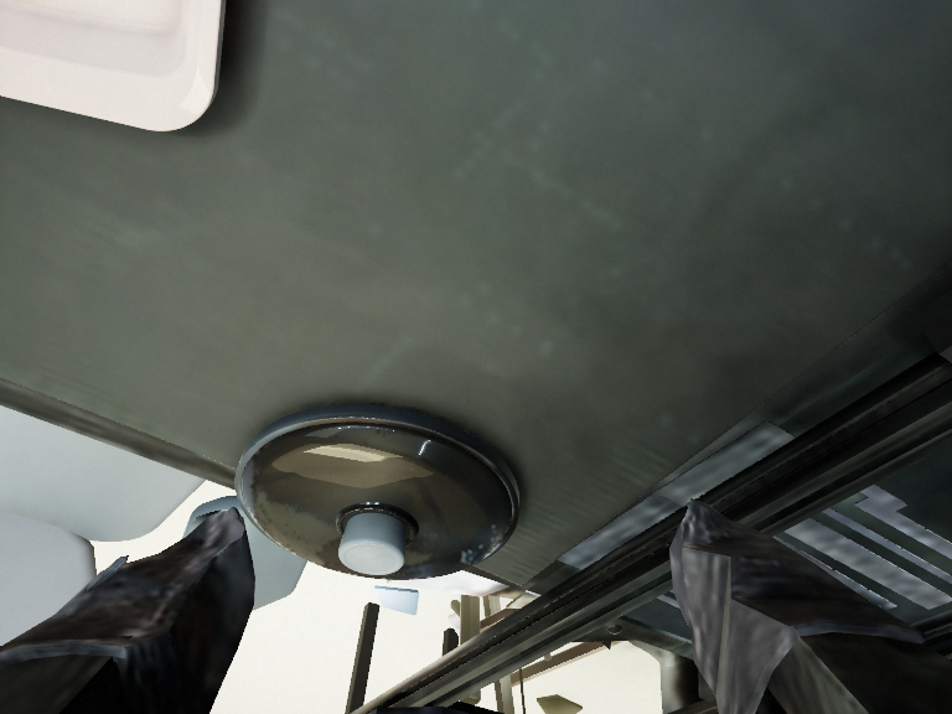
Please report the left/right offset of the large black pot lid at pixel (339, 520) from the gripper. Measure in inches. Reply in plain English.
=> For the fingers to line up with the large black pot lid at pixel (339, 520), the hand should shift 2.1in to the left.
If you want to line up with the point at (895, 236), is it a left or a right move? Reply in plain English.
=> Relative to the end effector, the point at (895, 236) falls on the right.
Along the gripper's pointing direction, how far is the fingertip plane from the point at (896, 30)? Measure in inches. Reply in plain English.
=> Moving straight along its axis, the tool tip reaches the level of the point at (896, 30) after 3.9in.
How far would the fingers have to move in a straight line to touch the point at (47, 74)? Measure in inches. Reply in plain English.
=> The straight-line distance between the gripper tips and the point at (47, 74) is 5.7in.
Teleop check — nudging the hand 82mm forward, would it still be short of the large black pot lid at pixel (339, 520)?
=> Yes
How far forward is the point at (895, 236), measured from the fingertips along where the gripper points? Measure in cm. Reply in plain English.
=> Projected onto the approach axis, the distance from the fingertips to the point at (895, 236) comes to 10.8cm.
